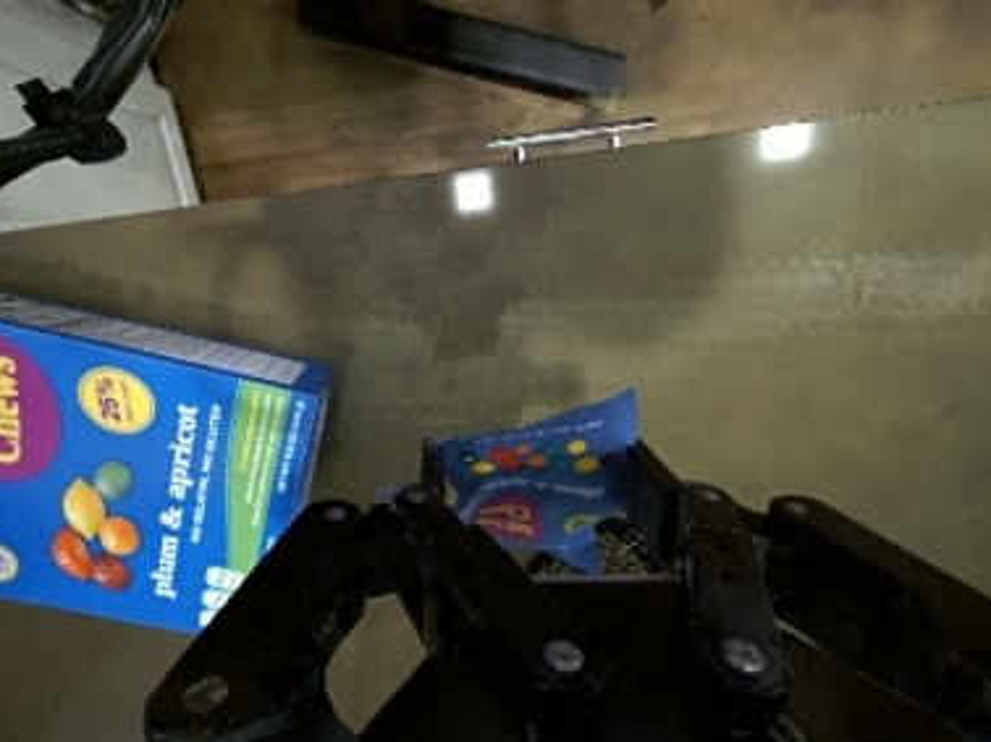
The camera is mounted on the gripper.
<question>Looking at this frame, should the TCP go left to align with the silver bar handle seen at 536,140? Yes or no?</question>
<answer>no</answer>
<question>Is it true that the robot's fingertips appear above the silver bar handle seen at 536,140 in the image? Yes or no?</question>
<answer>no</answer>
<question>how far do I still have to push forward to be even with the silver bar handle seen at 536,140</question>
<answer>roughly 26.3 centimeters</answer>
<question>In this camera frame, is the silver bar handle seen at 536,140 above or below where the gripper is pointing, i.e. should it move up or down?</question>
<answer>up</answer>
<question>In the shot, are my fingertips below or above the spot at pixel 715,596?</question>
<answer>above</answer>
